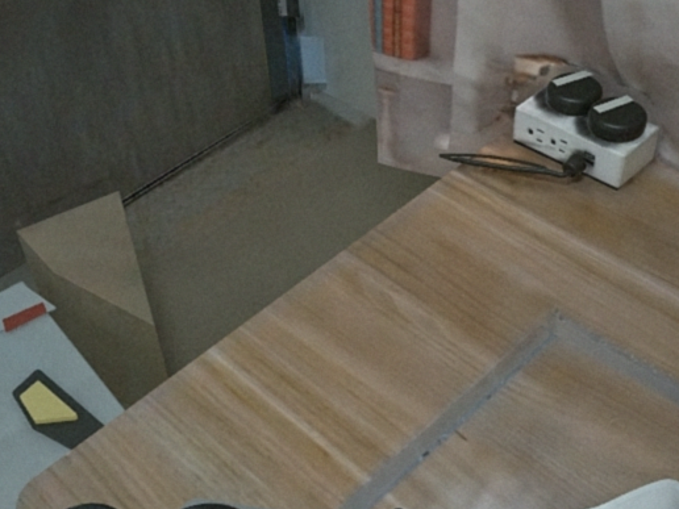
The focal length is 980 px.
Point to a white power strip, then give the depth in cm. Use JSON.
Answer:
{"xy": [553, 141], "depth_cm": 107.7}

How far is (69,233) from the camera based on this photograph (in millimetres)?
1880

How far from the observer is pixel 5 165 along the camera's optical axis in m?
2.131

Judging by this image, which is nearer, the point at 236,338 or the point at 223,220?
the point at 236,338

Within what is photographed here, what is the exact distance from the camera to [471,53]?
3.764 feet

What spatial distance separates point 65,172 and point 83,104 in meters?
0.170

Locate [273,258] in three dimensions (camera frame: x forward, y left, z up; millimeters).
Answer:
(2268, 154, -9)

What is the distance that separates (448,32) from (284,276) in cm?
115.2

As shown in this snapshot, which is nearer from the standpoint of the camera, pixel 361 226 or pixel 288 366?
pixel 288 366

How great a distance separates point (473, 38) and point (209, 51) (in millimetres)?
1394

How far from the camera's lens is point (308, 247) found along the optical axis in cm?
228.7

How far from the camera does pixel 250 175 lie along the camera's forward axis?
2.492m

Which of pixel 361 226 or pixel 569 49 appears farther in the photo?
pixel 361 226

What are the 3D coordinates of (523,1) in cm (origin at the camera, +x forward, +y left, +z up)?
(108.4, -20.3, 27.9)

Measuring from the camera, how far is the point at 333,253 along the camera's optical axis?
227.0cm

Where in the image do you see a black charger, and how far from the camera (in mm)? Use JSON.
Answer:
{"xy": [623, 116], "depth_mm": 1029}

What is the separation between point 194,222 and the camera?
2.371m

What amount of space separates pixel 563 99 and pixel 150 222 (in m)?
1.497

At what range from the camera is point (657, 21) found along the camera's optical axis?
94.8 cm
